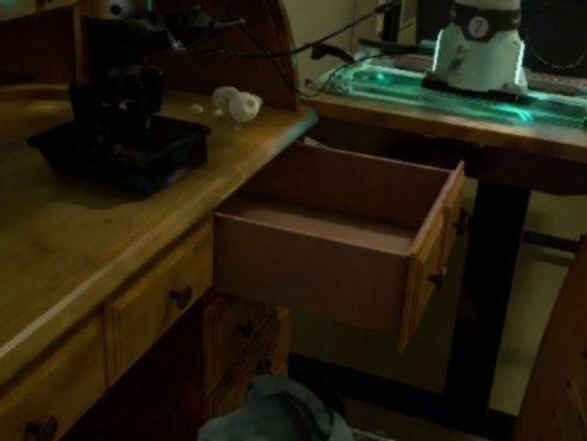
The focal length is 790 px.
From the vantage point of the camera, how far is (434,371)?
2.01 m

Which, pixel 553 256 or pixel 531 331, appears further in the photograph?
pixel 553 256

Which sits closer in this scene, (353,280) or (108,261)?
(108,261)

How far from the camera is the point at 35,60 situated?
1.32 metres

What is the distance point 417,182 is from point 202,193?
16.86 inches

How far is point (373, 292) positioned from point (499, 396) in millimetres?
1051

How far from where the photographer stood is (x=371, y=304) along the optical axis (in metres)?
1.03

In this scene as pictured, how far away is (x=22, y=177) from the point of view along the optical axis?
100.0 centimetres

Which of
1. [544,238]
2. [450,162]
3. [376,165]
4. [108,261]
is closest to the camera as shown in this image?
[108,261]

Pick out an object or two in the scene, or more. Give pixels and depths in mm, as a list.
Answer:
- toy (231, 100): 1131 mm
- drawer (228, 310): 1167 mm

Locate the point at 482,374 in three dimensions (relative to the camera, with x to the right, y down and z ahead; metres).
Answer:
(0.375, 0.304, 1.564)

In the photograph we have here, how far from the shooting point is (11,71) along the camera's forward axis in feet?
4.45

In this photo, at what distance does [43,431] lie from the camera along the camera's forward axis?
709 mm

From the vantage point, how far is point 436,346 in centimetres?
211.2

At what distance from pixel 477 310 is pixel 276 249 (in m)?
0.61

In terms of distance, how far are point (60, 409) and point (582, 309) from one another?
572 mm

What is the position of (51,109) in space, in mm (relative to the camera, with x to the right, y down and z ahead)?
(-379, -173, 1247)

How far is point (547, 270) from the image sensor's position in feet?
8.37
